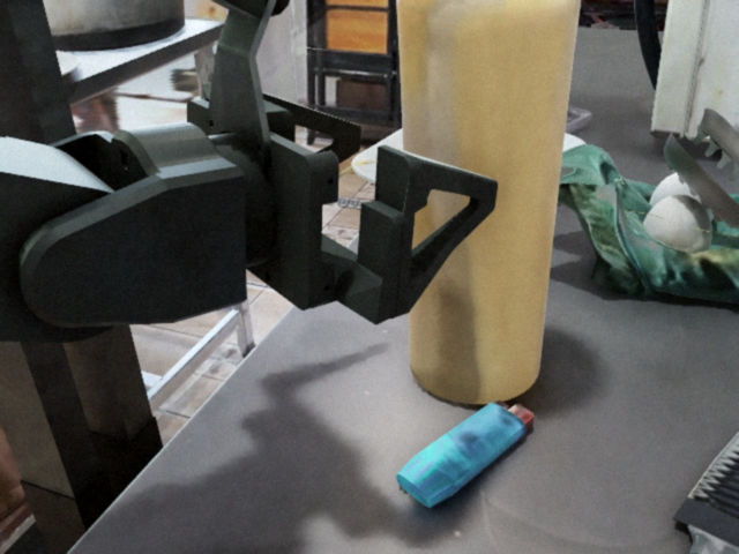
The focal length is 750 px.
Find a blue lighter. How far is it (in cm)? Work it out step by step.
Location: (465, 456)
Endpoints: (451, 430), (483, 469)
Size in pixels = √((483 − 451)² + (469 − 430)²) = 50 px
Physical size ≈ 2.7 cm
Distance from the camera = focal length × physical size ÷ size in pixels = 750 × 2.7 ÷ 50 = 40.5 cm
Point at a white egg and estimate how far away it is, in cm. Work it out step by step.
Location: (672, 234)
Endpoints: (652, 208), (712, 237)
Size in pixels = √((712 − 652)² + (237 − 208)²) = 67 px
Physical size ≈ 4.3 cm
Distance from the camera = focal length × physical size ÷ size in pixels = 750 × 4.3 ÷ 67 = 48.1 cm
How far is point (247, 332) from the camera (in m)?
2.001
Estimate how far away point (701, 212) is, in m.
0.495
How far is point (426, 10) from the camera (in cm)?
32.7
